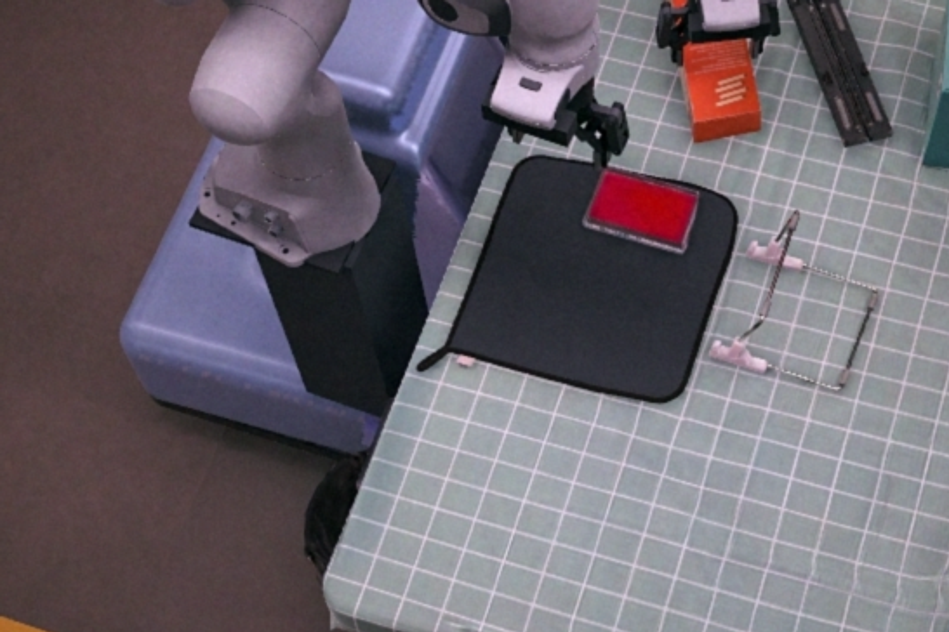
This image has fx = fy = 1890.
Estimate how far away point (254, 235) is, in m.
2.296
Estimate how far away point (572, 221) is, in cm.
228.9
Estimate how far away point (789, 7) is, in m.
2.423
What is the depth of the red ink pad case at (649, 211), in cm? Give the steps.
Actual span: about 12.8 cm
Opposite edges: (592, 195), (693, 224)
Span in the image = sqrt((693 - 592)^2 + (224 - 195)^2) = 105 px
Distance from the camera = focal length * actual span / span in the image = 1890 * 12.8 / 105 = 230.4 cm
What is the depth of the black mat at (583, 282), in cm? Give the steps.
Actual span: about 28.6 cm
Opposite edges: (478, 261), (712, 309)
Span in the image = sqrt((712 - 478)^2 + (309 - 261)^2) = 239 px
Distance from the camera = focal length * actual span / span in the image = 1890 * 28.6 / 239 = 226.2 cm
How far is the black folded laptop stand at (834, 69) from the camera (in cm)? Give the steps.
Actual span: about 6.6 cm
Opposite edges: (817, 77), (863, 58)
Span in the image = sqrt((863 - 817)^2 + (77 - 58)^2) = 50 px
Distance from the camera = focal length * actual span / span in the image = 1890 * 6.6 / 50 = 249.5 cm
